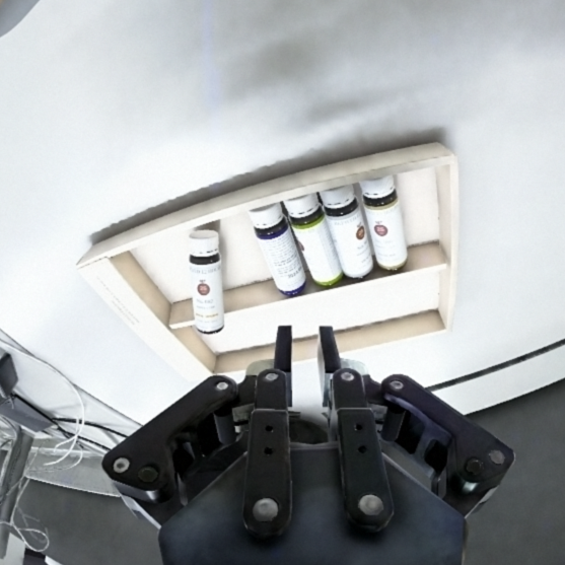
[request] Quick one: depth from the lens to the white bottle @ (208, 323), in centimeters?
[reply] 24.6 cm.
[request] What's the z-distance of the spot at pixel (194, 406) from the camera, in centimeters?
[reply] 10.5 cm.
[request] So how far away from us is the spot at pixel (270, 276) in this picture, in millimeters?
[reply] 272 mm.
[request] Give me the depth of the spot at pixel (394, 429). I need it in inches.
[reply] 4.3 in.
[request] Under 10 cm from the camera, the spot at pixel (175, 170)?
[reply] No.
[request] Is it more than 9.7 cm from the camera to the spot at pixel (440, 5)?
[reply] Yes.
